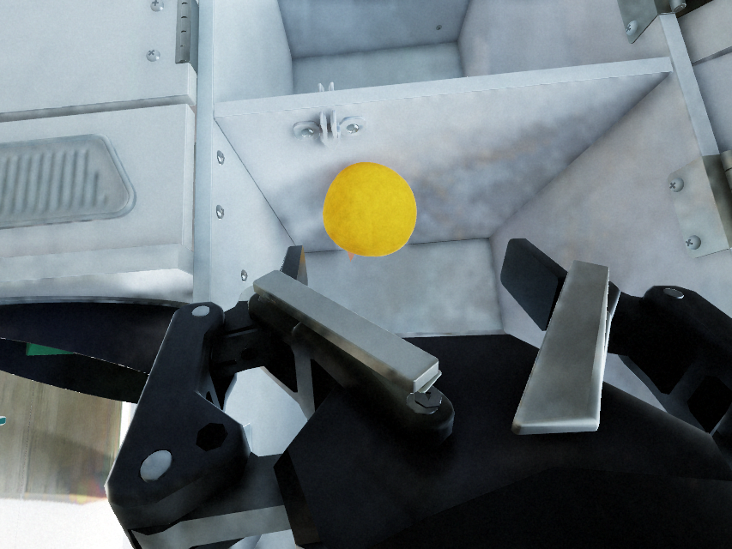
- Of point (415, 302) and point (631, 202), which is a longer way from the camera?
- Point (415, 302).
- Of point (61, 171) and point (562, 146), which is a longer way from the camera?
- Point (562, 146).
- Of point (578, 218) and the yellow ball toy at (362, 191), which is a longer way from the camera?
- Point (578, 218).
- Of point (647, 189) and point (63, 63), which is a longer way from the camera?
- Point (647, 189).
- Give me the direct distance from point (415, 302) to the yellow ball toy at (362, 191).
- Around 24.1 cm.
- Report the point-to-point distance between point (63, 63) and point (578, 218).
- Around 34.1 cm.
